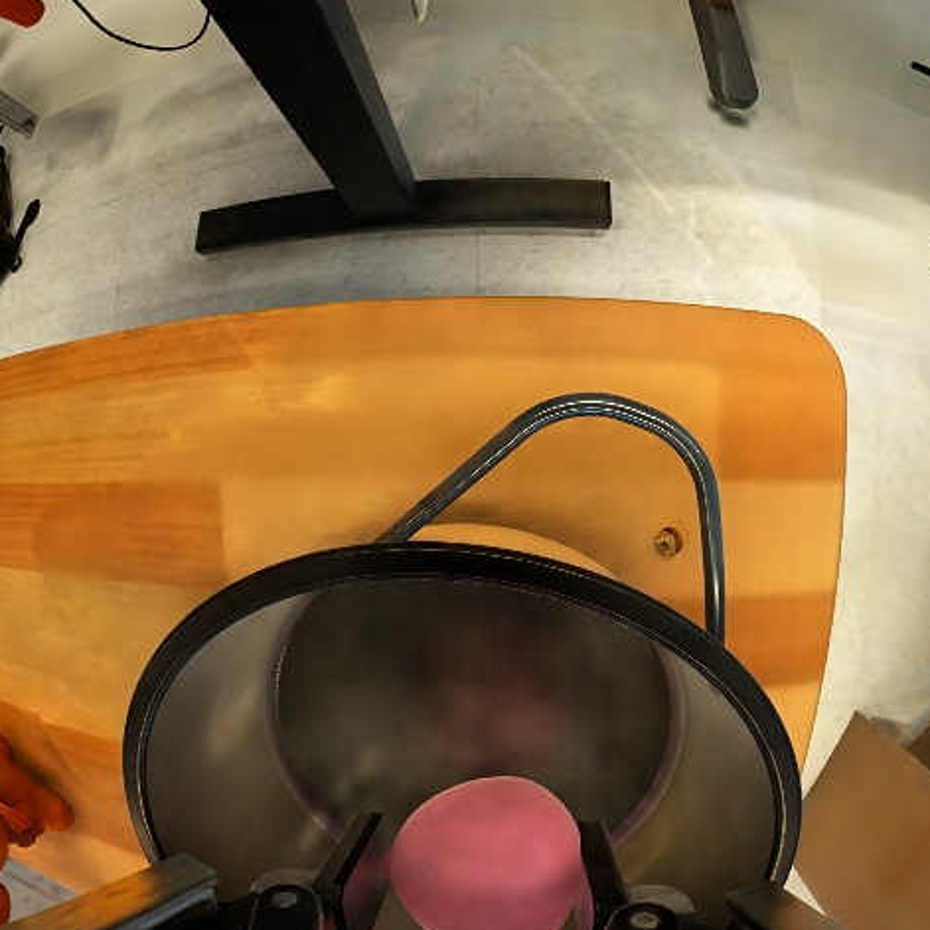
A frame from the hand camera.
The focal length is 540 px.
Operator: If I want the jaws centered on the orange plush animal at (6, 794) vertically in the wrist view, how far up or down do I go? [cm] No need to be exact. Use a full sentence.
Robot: In the wrist camera image, the vertical offset of the orange plush animal at (6, 794) from the gripper's pointing line is 3 cm down.
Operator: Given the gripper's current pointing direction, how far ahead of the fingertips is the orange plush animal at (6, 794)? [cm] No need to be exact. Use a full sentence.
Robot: Along where the gripper points, the separation between its tips and the orange plush animal at (6, 794) is 1 cm.
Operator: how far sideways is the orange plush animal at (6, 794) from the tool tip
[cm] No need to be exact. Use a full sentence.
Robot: Compared with the fingertips, the orange plush animal at (6, 794) sits off to the side by 19 cm left.
